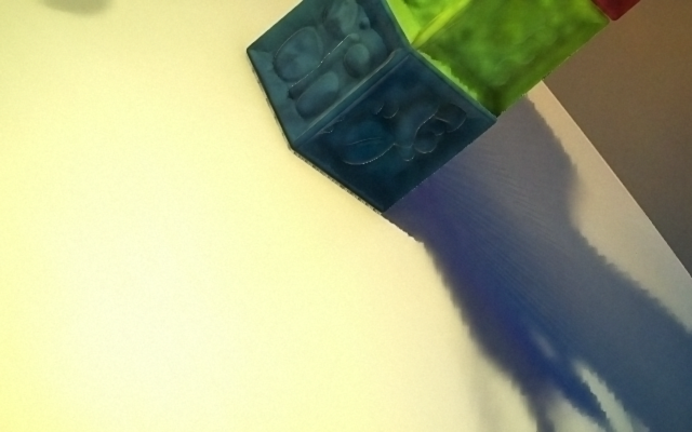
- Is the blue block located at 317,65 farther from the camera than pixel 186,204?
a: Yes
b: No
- a: Yes
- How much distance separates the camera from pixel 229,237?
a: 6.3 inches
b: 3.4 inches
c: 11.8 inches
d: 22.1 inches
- d: 22.1 inches
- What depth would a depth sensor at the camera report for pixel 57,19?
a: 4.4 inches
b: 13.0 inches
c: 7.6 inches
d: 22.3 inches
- d: 22.3 inches
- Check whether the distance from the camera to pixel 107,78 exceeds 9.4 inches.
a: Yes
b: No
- a: Yes
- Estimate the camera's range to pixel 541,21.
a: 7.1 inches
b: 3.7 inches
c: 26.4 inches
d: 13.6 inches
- c: 26.4 inches
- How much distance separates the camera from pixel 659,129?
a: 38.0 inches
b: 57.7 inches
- b: 57.7 inches
